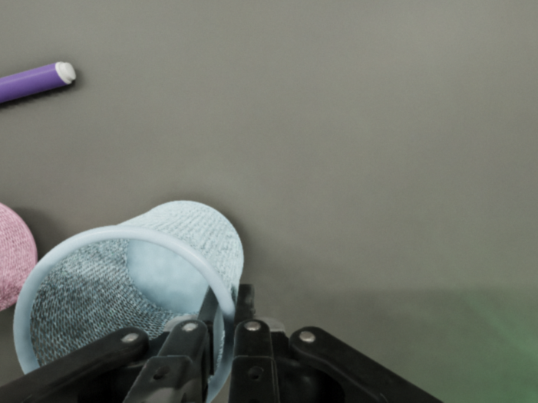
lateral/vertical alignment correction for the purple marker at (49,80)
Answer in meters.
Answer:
left: 0.132; up: 0.123
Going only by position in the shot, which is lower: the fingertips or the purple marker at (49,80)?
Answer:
the fingertips
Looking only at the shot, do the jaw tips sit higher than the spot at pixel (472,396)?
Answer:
yes
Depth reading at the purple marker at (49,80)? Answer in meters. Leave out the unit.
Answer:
0.224
